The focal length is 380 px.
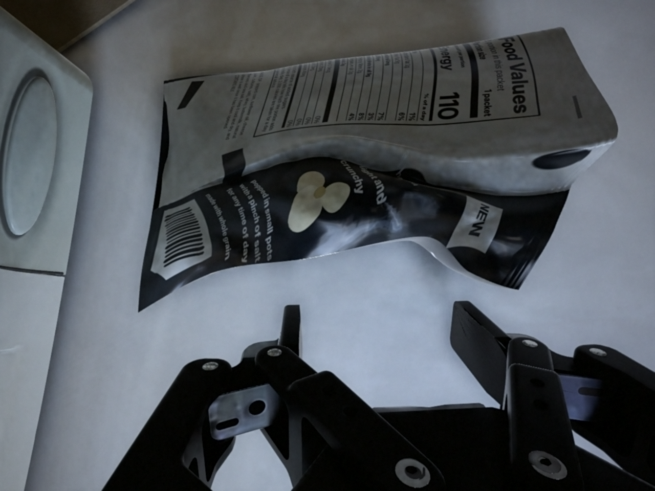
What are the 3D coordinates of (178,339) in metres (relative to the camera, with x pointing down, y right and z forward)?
(0.046, -0.074, 0.186)

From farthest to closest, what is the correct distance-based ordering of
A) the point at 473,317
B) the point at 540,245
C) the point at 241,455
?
the point at 241,455
the point at 473,317
the point at 540,245

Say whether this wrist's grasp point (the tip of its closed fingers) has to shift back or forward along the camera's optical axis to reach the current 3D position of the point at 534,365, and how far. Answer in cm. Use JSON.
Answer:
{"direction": "back", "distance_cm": 6.3}

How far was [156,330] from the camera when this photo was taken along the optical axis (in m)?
0.187

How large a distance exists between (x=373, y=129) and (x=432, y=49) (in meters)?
0.048

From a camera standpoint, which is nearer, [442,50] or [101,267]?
[442,50]

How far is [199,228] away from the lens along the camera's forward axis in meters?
0.142

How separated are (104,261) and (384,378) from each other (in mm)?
152

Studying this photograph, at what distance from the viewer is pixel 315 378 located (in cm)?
9.5

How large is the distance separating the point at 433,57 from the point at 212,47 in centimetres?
12.1

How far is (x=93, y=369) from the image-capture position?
0.187 m

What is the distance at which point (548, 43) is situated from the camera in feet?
0.457

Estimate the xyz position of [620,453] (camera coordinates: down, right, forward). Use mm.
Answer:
(59, 83, 106)

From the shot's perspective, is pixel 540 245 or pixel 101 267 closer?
pixel 540 245

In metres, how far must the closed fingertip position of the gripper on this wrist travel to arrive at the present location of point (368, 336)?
0.016

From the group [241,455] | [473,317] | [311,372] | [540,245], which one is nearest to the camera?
[311,372]

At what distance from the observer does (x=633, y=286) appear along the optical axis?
0.178m

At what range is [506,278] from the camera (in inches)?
5.23

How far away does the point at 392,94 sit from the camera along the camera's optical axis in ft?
0.465

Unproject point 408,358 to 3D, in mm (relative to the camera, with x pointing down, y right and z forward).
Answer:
(54, 38, 180)

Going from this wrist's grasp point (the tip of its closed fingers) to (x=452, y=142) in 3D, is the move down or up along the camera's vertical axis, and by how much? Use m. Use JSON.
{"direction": "up", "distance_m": 0.068}

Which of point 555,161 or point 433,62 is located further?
point 433,62

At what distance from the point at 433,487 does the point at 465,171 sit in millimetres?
97

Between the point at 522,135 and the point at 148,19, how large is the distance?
20.1cm

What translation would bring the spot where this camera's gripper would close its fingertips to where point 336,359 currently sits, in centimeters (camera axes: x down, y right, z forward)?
(2.2, -1.7, 1.0)

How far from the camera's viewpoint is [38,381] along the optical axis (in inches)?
6.61
